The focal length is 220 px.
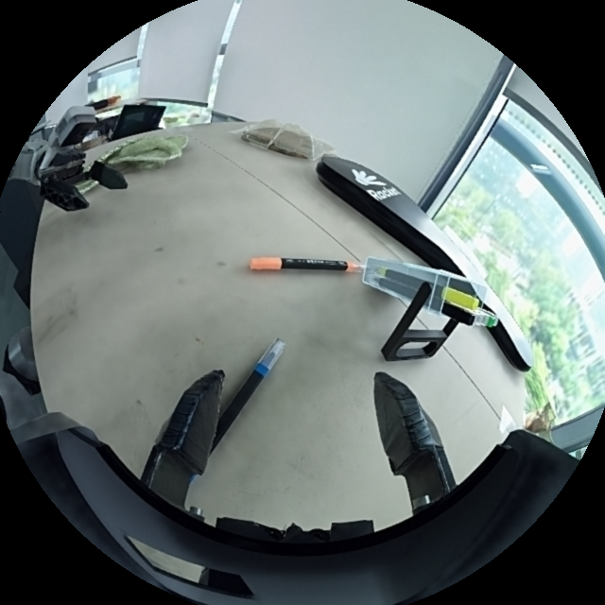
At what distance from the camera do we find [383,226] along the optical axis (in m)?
0.37

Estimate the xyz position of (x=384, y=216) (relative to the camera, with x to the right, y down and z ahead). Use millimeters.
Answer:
(144, -150, 349)

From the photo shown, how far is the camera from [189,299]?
0.19m

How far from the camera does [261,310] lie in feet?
0.68

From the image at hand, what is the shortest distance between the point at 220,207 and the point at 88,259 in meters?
0.19

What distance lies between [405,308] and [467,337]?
14.4cm

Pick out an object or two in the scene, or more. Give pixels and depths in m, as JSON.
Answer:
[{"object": "blue-capped pen", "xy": [266, 361], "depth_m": 0.168}, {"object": "light green towel", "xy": [135, 156], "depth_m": 0.262}, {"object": "black racket bag", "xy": [392, 201], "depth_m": 0.371}, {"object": "brown package", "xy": [286, 142], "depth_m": 0.435}, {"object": "orange-capped pen", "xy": [314, 265], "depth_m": 0.247}]

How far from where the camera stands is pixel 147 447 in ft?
0.36

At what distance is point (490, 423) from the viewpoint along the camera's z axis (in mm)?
206

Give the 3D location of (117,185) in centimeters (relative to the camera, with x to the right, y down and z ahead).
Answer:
(-24.9, -15.7, 19.3)

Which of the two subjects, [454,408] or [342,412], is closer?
[342,412]

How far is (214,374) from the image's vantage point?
10.0cm

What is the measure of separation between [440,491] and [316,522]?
133 millimetres

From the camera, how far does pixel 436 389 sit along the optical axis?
214 millimetres

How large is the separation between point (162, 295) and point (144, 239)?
91 millimetres

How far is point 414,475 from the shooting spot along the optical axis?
62 millimetres

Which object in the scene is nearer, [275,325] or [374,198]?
[275,325]

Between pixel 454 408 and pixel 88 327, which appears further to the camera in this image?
pixel 454 408
